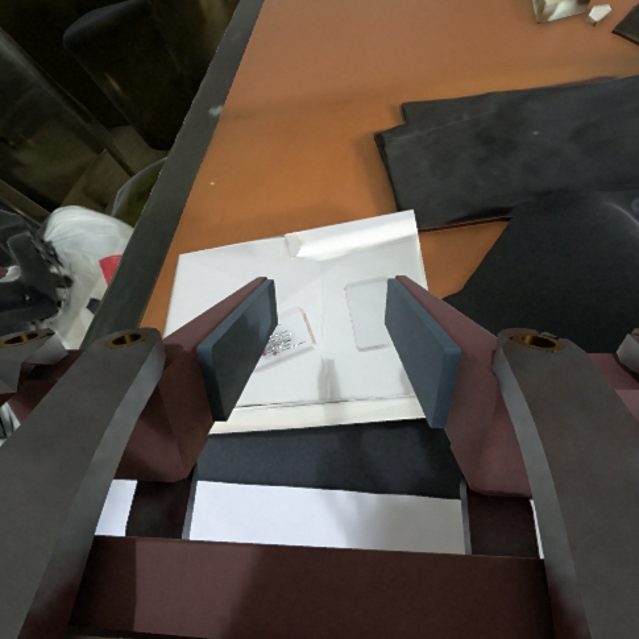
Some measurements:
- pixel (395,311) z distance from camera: 0.09 meters
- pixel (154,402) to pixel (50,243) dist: 0.54 meters
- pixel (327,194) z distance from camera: 0.32 meters
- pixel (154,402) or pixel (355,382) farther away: pixel (355,382)
